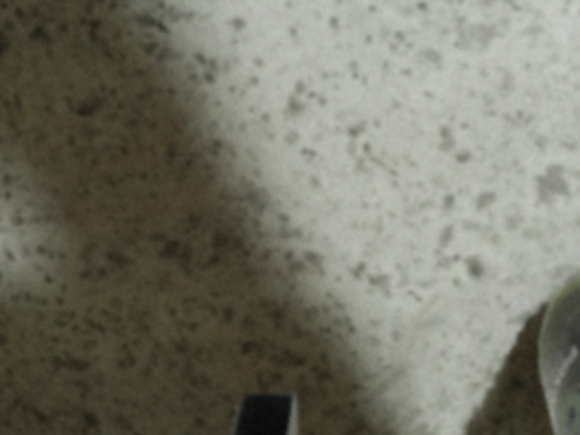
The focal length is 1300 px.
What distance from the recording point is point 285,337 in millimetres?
512

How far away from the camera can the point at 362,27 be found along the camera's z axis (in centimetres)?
47.0

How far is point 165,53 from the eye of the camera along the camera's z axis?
478 millimetres

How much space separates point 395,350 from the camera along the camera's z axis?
1.676ft

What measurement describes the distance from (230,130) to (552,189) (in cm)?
12.2

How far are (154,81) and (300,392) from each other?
0.444 ft

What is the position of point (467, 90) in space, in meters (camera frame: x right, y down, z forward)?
(0.065, -0.047, 0.475)

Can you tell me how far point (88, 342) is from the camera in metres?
0.517

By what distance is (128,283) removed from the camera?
1.667ft

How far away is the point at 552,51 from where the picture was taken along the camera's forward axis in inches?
18.42

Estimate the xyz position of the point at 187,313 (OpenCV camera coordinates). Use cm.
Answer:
(-3.9, 3.7, 51.1)

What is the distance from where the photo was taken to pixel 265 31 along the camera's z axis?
473mm

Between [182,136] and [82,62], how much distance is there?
0.044m

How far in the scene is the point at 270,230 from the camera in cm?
49.8

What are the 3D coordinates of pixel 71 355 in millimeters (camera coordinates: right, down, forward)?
(-84, 54, 520)

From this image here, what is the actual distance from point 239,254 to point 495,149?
0.105 m
